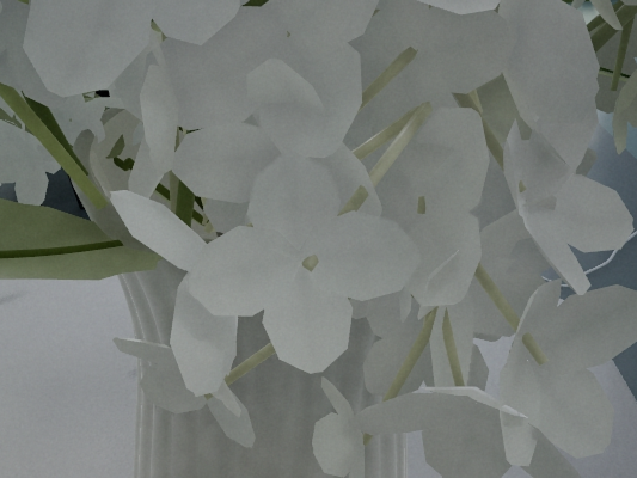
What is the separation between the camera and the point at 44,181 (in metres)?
0.10

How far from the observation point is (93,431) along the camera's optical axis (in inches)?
12.37

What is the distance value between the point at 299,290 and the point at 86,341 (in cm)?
38.0

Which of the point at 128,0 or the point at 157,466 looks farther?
the point at 157,466

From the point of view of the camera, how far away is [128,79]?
4.8 cm

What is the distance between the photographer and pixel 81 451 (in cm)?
30.4

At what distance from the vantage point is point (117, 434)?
12.36 inches

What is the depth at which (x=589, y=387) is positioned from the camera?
0.152 ft

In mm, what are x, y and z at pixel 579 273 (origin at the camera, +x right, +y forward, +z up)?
(21, 44, -3)

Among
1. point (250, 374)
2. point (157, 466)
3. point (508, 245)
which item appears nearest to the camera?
point (508, 245)

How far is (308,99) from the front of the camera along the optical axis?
38 millimetres

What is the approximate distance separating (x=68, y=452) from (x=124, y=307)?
4.77 inches

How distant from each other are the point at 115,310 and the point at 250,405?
0.33 metres

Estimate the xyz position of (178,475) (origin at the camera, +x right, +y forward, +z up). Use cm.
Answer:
(-3.2, 12.2, -5.4)

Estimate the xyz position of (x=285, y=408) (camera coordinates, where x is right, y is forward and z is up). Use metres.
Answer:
(-0.006, 0.103, -0.033)

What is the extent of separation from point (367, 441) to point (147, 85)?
3.8 cm

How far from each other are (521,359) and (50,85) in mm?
41

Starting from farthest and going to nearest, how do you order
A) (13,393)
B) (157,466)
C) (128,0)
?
(13,393), (157,466), (128,0)

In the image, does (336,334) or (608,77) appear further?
(608,77)

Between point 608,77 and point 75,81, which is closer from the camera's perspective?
point 75,81

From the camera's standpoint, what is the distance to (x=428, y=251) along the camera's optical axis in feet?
0.15

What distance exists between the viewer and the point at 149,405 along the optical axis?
12.4 cm
